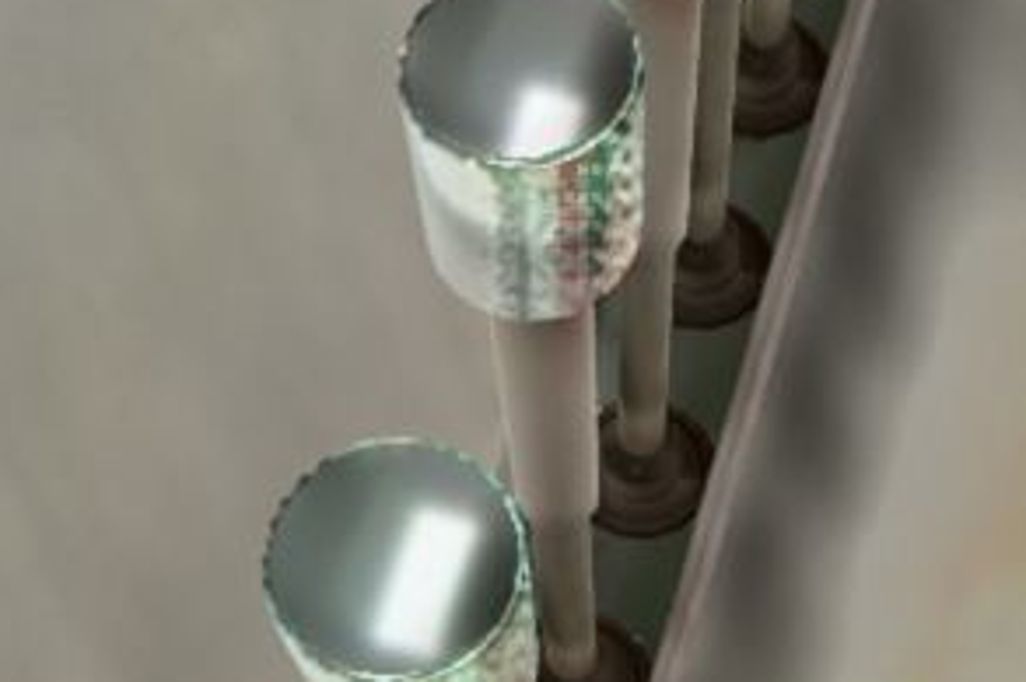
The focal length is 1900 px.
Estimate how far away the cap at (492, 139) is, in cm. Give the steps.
Physical span ≈ 2.5 cm
Edge pixels: (407, 139), (644, 139)
Span in pixels = 644 - 407 = 237 px
Depth = focal length · physical span / span in pixels = 1900 · 2.5 / 237 = 20.0 cm
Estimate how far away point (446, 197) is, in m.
0.202
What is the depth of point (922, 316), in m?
0.410
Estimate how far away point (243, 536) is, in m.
0.405
